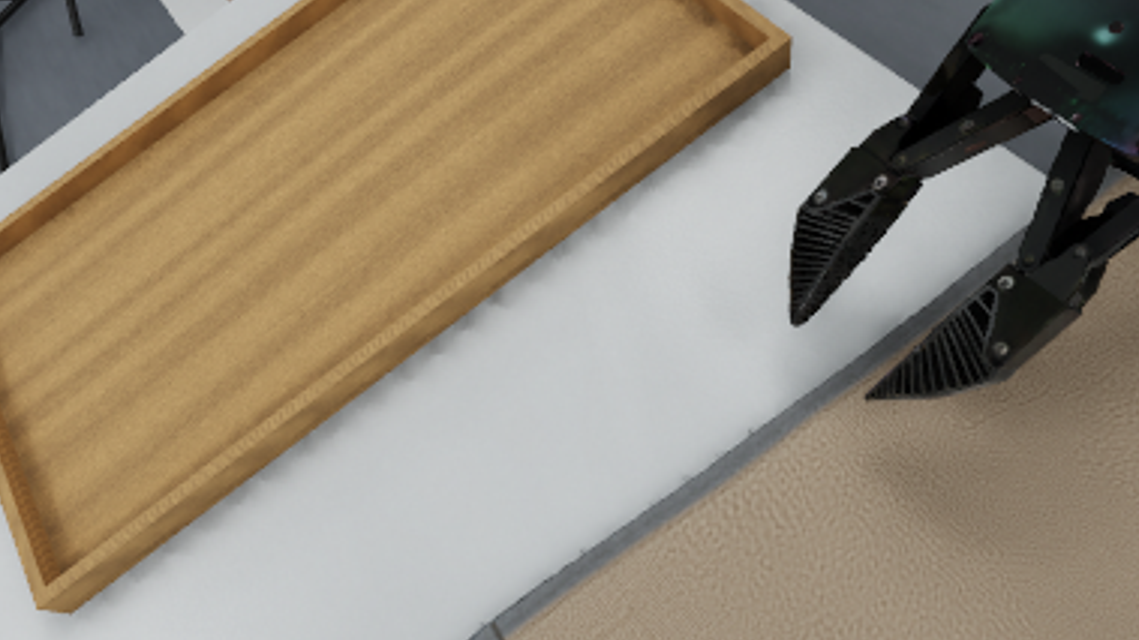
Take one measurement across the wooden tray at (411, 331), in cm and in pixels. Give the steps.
Actual span ≈ 49.2 cm
Opposite edges: (45, 609), (780, 52)
Apparent span = √((780 - 45)² + (609 - 52)²) = 922 px
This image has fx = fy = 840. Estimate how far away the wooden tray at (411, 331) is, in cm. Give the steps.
Depth = focal length × actual span / apparent span = 840 × 49.2 / 922 = 44.8 cm
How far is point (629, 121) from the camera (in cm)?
48.1
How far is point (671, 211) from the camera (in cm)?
45.9
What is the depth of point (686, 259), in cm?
44.6
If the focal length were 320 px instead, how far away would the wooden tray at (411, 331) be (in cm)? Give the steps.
Depth = focal length × actual span / apparent span = 320 × 49.2 / 922 = 17.1 cm
